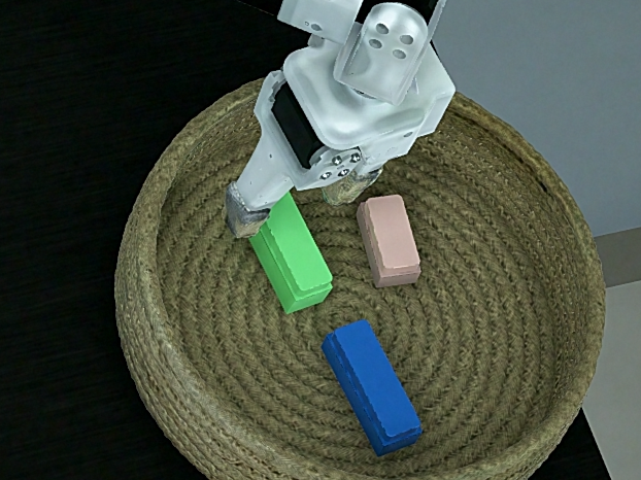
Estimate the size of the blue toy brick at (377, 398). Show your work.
True span ≈ 5.8 cm
Edge pixels: (341, 327), (403, 448)
Span in pixels = √((403 − 341)² + (448 − 327)²) = 136 px
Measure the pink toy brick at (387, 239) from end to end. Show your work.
True span ≈ 4.0 cm
Edge pixels: (376, 196), (400, 284)
Span in pixels = √((400 − 376)² + (284 − 196)²) = 91 px
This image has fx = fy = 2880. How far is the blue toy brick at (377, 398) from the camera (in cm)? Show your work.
Distance = focal length × true span ÷ span in pixels = 2880 × 5.8 ÷ 136 = 122.8 cm
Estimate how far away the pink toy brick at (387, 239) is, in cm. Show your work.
Distance = focal length × true span ÷ span in pixels = 2880 × 4.0 ÷ 91 = 126.6 cm
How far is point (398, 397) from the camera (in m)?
1.225
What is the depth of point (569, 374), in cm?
125.2
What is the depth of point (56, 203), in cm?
125.8
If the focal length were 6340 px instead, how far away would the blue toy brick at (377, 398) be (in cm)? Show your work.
Distance = focal length × true span ÷ span in pixels = 6340 × 5.8 ÷ 136 = 270.4 cm
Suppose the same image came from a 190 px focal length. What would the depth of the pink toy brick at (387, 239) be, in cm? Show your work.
Distance = focal length × true span ÷ span in pixels = 190 × 4.0 ÷ 91 = 8.4 cm
